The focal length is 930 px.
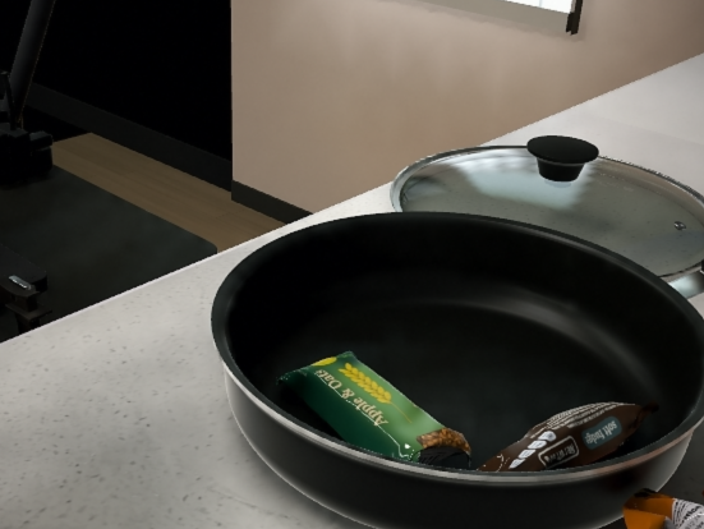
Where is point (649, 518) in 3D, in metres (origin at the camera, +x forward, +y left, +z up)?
(0.405, -0.128, -0.109)

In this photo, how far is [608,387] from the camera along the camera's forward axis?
57.1cm

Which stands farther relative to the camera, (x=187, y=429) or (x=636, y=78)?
(x=636, y=78)

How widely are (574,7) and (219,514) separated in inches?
68.22

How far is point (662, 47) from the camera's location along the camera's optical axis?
187.5 centimetres

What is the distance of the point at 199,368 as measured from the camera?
1.876 feet

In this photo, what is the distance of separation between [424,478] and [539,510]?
0.056 metres

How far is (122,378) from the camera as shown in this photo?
558 mm

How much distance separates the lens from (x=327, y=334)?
2.000 ft

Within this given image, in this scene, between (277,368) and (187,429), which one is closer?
(187,429)

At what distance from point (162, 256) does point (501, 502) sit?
47.7 cm

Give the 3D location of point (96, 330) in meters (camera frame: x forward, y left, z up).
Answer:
(0.604, 0.166, -0.043)

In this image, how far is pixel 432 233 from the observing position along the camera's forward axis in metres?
0.646

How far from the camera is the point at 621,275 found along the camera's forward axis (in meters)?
0.594

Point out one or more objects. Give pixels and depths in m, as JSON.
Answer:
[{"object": "green snack bar", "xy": [346, 385], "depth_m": 0.512}]

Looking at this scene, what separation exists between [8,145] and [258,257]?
45.7 cm

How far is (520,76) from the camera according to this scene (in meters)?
2.108

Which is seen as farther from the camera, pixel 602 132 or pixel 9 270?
pixel 602 132
